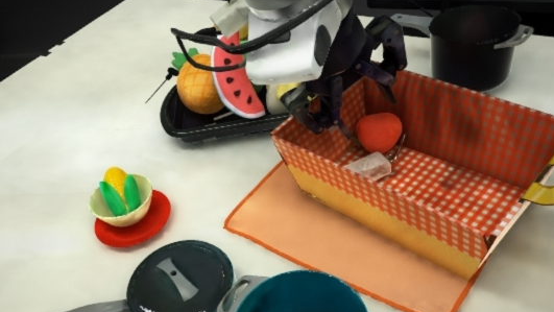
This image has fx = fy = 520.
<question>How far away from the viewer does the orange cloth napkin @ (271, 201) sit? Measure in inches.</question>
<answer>25.4</answer>
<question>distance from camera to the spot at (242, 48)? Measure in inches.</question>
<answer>17.3</answer>
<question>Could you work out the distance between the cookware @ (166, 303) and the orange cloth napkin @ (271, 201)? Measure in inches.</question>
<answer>7.6</answer>
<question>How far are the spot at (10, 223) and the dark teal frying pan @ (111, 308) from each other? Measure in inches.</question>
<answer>10.1</answer>
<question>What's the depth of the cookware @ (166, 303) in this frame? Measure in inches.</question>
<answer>20.0</answer>
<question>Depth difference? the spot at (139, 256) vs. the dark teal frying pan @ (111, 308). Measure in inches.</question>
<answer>3.2</answer>
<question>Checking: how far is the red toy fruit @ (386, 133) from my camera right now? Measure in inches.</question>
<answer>25.0</answer>
